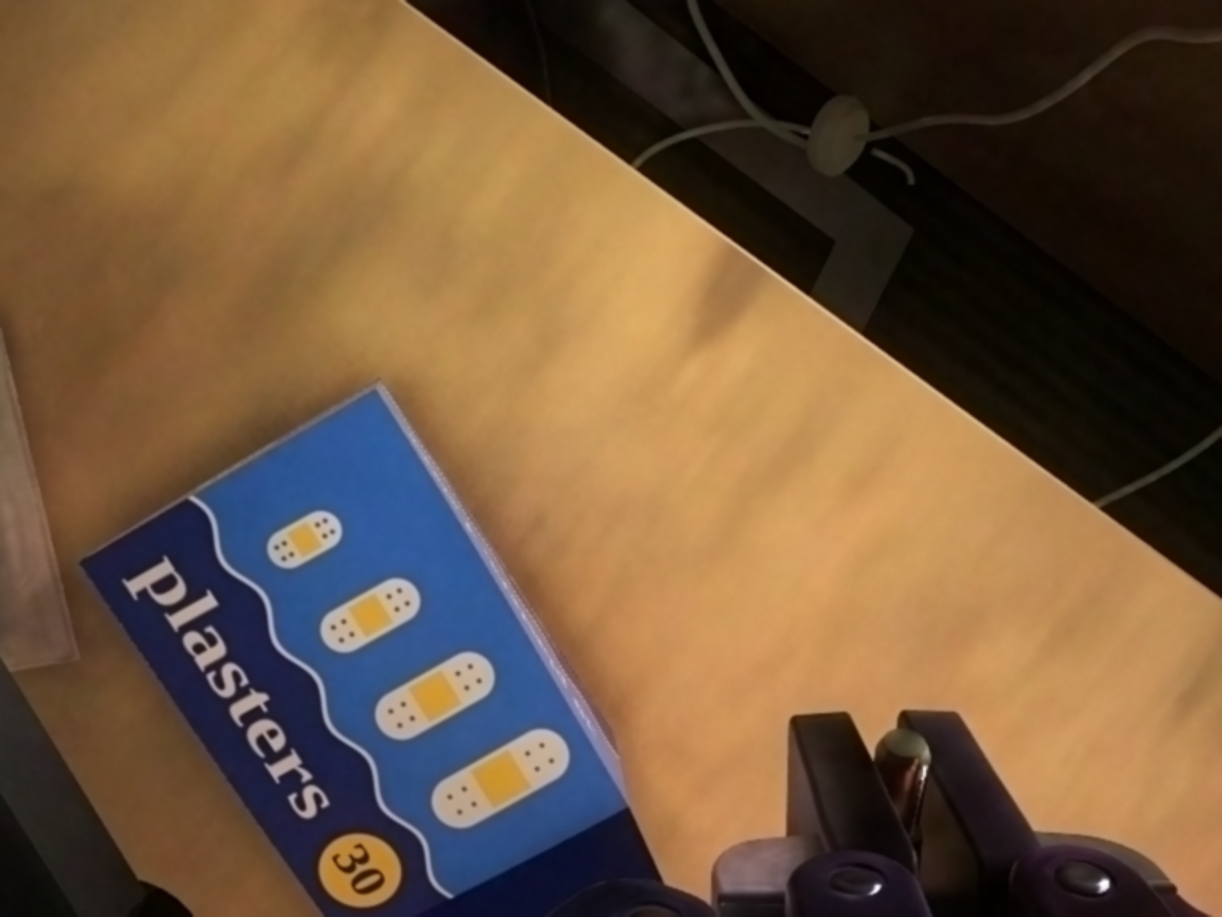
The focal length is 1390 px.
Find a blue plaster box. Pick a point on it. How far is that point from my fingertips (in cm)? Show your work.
Where the fingertips would meet: at (868, 784), depth ≈ 16.8 cm
Blue plaster box: at (315, 694), depth ≈ 29.1 cm
Ahead = object depth - fingertip depth = 29.1 - 16.8 = 12.3 cm
Right of the fingertips ≈ -9.3 cm
Down from the fingertips ≈ 1.0 cm
Straight-line distance = √(ahead² + right² + down²) = √(12.3² + (-9.3)² + 1.0²) = 15.5 cm
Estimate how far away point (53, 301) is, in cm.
31.4
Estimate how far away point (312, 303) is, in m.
0.32
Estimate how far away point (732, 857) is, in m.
0.14
